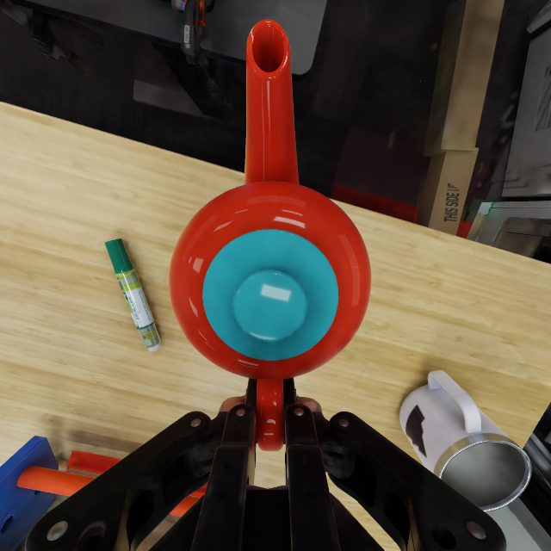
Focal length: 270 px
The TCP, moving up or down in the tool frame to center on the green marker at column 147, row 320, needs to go 0.017m down.
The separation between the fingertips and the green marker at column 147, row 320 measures 0.200m.
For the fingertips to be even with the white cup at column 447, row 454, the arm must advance 0.067m.
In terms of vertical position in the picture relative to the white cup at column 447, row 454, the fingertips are further up.
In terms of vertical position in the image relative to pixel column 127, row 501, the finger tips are further up.
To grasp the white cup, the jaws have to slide right.
